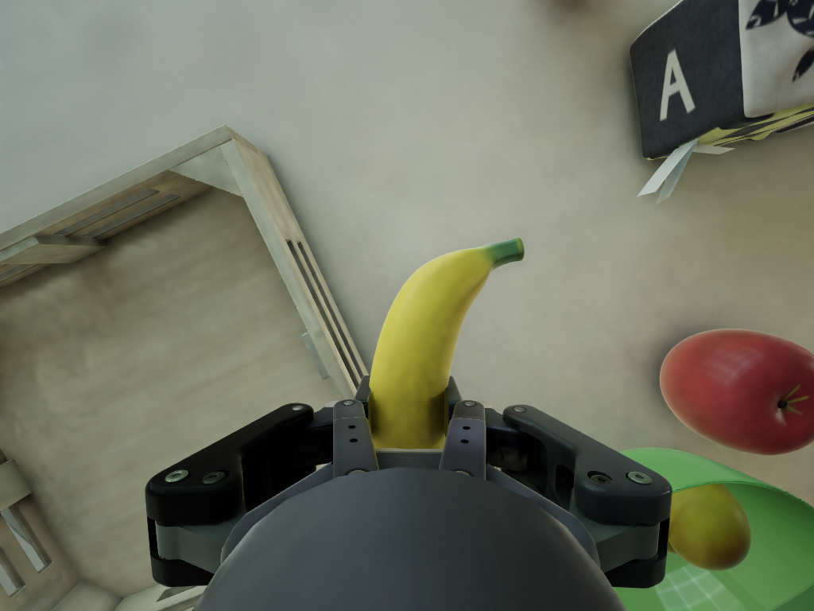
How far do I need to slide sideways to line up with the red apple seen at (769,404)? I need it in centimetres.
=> right by 19.9
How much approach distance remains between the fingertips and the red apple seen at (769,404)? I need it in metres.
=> 0.006
